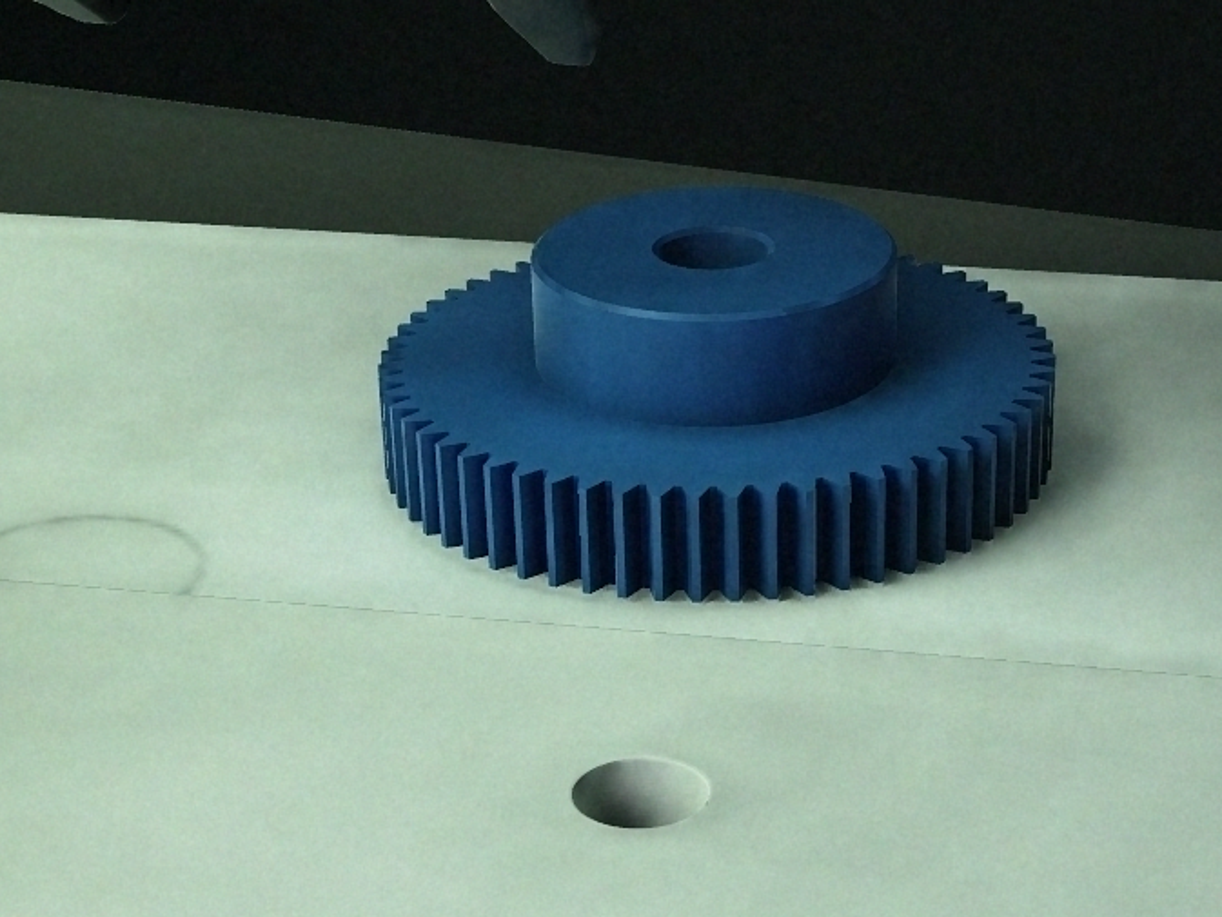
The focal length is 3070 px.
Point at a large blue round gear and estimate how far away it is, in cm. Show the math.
Location: (754, 433)
Endpoints: (379, 394), (1054, 394)
Size in the image = 1054 - 379 = 675 px
Physical size ~ 6.0 cm
Distance from the camera = focal length * physical size / size in the image = 3070 * 6.0 / 675 = 27.3 cm
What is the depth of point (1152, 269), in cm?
34.4
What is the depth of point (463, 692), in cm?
21.8
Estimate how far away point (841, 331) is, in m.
0.269
